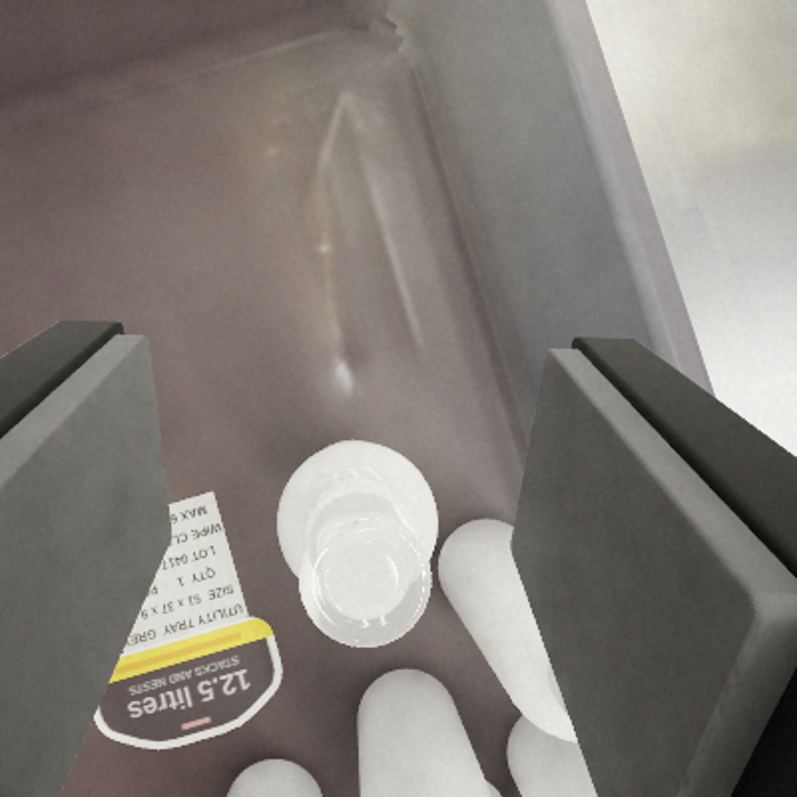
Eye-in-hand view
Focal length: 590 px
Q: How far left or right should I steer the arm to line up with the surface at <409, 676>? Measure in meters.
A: right: 0.023 meters
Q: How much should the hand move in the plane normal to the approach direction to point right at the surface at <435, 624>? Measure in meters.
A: right: 0.034 meters and down: 0.150 meters
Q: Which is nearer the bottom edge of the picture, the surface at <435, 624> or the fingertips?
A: the surface at <435, 624>
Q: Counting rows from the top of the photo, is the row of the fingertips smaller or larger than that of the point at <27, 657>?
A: smaller
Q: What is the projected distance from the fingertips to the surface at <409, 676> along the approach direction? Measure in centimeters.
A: roughly 9.9 centimeters
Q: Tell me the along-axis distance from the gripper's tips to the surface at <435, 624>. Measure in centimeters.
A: roughly 11.6 centimeters
